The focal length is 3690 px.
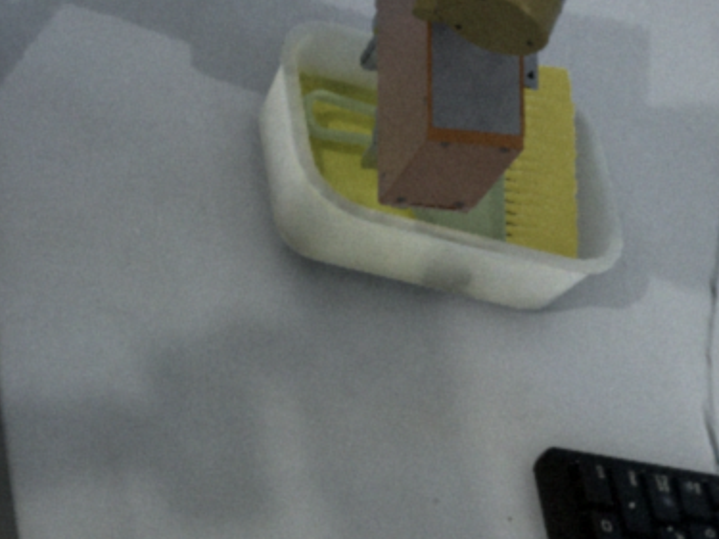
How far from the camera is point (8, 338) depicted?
1647 mm

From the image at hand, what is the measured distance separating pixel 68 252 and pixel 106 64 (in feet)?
0.429

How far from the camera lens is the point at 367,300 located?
5.840ft

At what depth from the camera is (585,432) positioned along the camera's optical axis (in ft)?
5.903

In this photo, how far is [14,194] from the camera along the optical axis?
1.705 m

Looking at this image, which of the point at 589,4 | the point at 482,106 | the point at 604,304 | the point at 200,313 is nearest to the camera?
the point at 482,106

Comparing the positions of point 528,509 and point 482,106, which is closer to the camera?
point 482,106

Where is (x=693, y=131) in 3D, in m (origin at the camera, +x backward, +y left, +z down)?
(-1.993, -0.180, -0.075)

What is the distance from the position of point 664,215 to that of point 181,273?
0.321 meters

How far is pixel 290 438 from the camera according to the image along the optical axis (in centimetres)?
169.6

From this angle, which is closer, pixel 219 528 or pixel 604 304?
pixel 219 528

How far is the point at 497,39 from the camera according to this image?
147.0 centimetres

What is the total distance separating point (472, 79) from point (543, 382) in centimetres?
25.3

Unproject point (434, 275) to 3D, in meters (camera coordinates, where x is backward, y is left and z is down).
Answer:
(-1.789, -0.036, 0.003)

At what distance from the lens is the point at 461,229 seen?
1.789 meters

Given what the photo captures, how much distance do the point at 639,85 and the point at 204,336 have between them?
385 mm

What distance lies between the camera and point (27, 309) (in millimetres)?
1664
